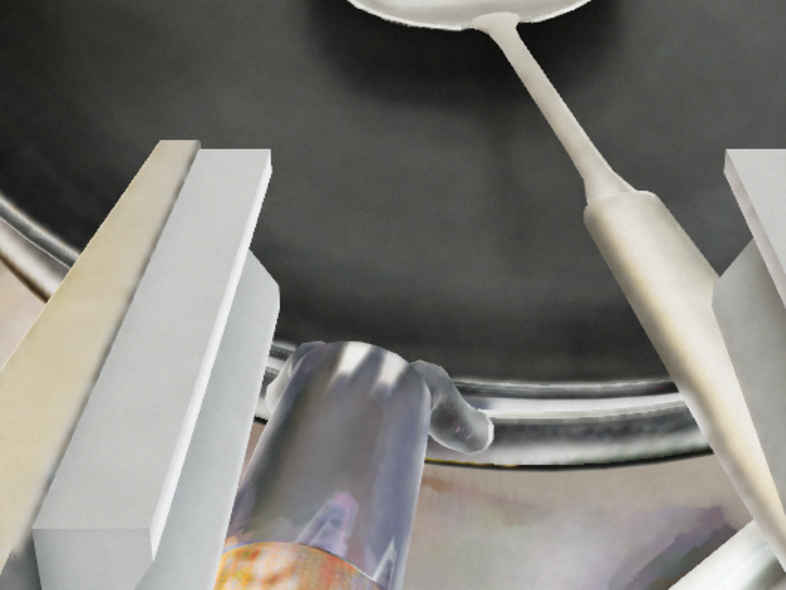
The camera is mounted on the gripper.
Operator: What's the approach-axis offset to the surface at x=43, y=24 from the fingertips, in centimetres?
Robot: 22.2 cm.
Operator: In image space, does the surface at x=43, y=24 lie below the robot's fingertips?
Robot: No.
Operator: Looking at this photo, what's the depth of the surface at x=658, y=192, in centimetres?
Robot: 37.6 cm.
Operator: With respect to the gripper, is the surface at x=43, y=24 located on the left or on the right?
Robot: Left.
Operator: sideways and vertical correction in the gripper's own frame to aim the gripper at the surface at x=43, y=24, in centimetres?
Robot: 11.9 cm left / 5.0 cm down.
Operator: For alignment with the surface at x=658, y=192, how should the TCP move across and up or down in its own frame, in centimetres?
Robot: 5.4 cm right / 9.6 cm down.
